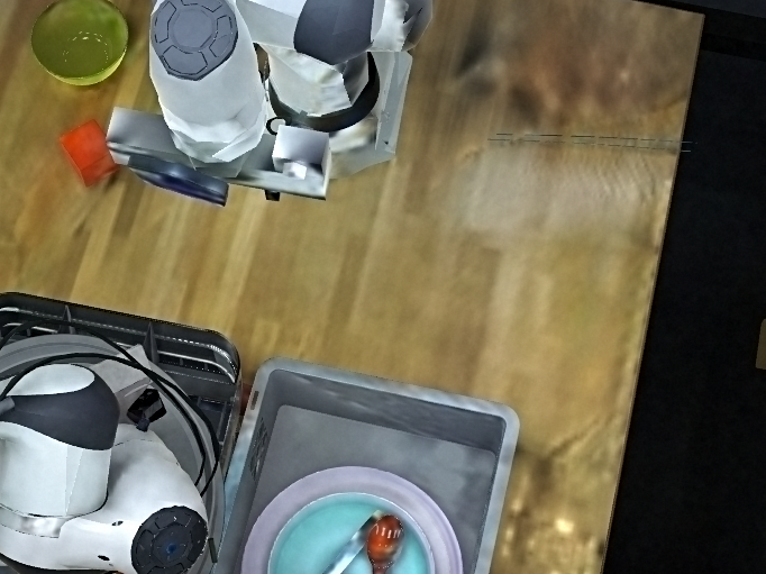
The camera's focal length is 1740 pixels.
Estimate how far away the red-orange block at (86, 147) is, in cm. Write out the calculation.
True size: about 6.9 cm
Edges: (76, 129), (103, 177)
Apparent size = sqrt((103 - 76)^2 + (177 - 129)^2) = 55 px
Distance = focal length * true size / apparent size = 1740 * 6.9 / 55 = 218.3 cm
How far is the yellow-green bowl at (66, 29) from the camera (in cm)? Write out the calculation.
True size: about 12.4 cm
Edges: (47, 71), (114, 4)
Apparent size = sqrt((114 - 47)^2 + (71 - 4)^2) = 95 px
Distance = focal length * true size / apparent size = 1740 * 12.4 / 95 = 227.1 cm
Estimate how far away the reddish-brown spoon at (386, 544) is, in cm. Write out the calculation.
True size: about 4.0 cm
Edges: (367, 544), (403, 544)
Apparent size = 403 - 367 = 36 px
Distance = focal length * true size / apparent size = 1740 * 4.0 / 36 = 193.3 cm
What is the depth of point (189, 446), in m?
1.863
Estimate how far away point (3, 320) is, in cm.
197.4
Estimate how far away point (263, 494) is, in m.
1.980
